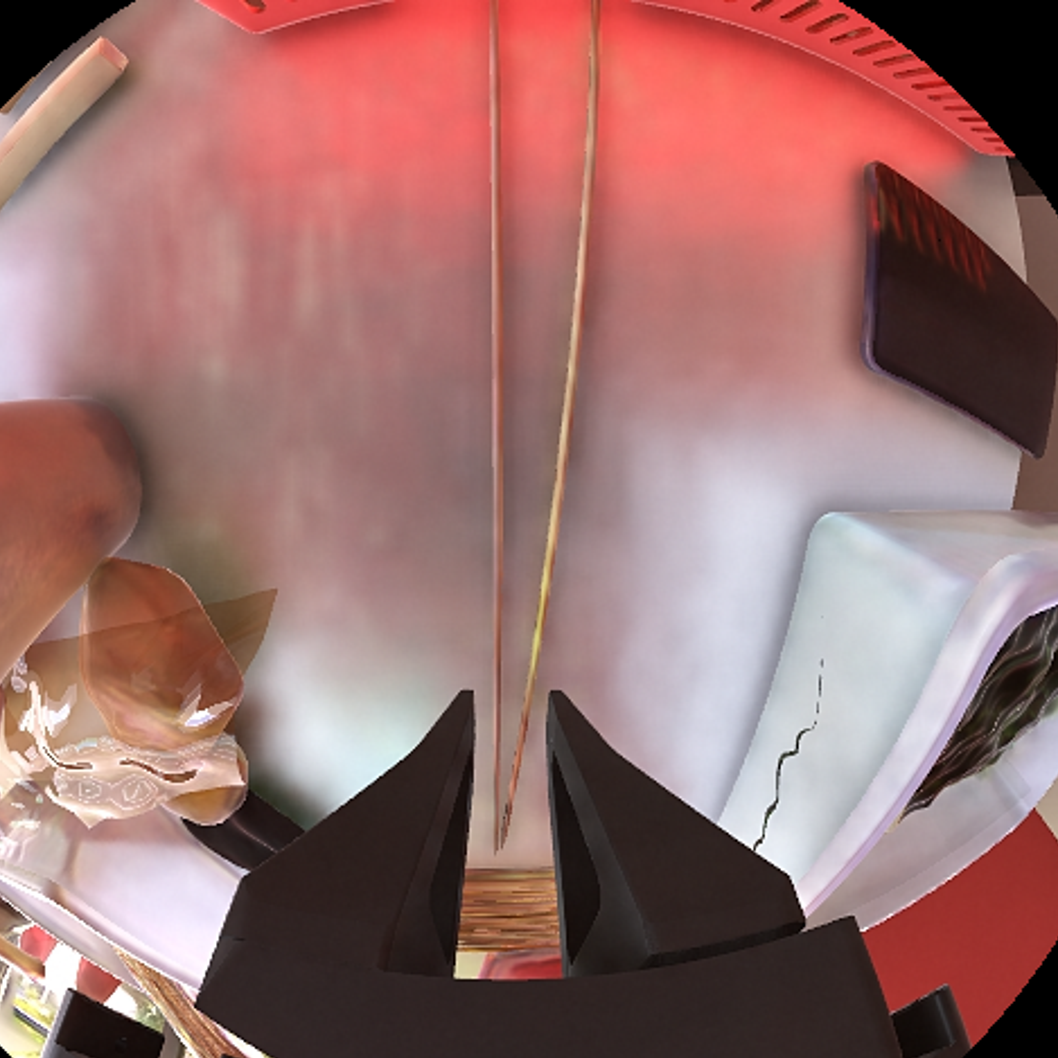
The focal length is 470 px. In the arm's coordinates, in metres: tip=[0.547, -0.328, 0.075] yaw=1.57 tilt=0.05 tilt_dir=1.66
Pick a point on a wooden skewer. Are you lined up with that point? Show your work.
Wooden skewer: pixel (497, 233)
Where the gripper would land: (503, 619)
Gap right in the image ≈ -0.001 m
Gap up in the image ≈ 0.114 m
Image right, in the arm's axes = (cos(yaw), sin(yaw)) = (cos(1.57), sin(1.57)) = (0.001, 1.000)
Image up, in the arm's axes = (-sin(yaw), cos(yaw)) = (-1.000, 0.001)
Move = gap right * image right + gap up * image up = -0.001 * (0.001, 1.000) + 0.114 * (-1.000, 0.001) = (-0.114, -0.001) m
Target = tip + move = (0.547, -0.328) + (-0.114, -0.001) = (0.433, -0.329) m
Distance to move = sqrt((-0.114)^2 + (-0.001)^2) = 0.114 m
Lined up (within 0.02 m)? 0.114 >= 0.02, so no
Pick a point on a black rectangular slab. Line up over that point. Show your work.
Black rectangular slab: pixel (941, 325)
Where the gripper would land: (503, 619)
Gap right in the image ≈ 0.161 m
Gap up in the image ≈ 0.117 m
Image right, in the arm's axes = (cos(yaw), sin(yaw)) = (cos(1.57), sin(1.57)) = (0.001, 1.000)
Image up, in the arm's axes = (-sin(yaw), cos(yaw)) = (-1.000, 0.001)
Move = gap right * image right + gap up * image up = 0.161 * (0.001, 1.000) + 0.117 * (-1.000, 0.001) = (-0.117, 0.161) m
Target = tip + move = (0.547, -0.328) + (-0.117, 0.161) = (0.430, -0.167) m
Distance to move = sqrt((-0.117)^2 + 0.161^2) = 0.199 m
Lined up before the move (within 0.02 m)? 0.199 >= 0.02, so no
